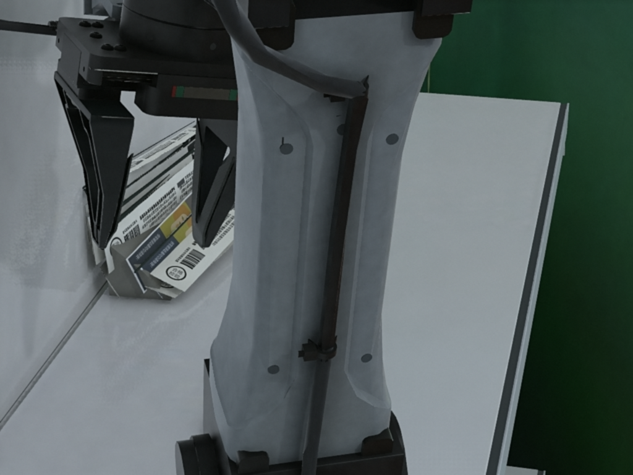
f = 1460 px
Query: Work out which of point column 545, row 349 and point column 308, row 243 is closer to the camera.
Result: Point column 308, row 243 is closest.
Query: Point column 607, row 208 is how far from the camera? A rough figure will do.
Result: About 183 centimetres.
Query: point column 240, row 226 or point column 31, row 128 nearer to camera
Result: Closer: point column 240, row 226
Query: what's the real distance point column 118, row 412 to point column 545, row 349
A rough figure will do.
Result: It's about 129 centimetres.
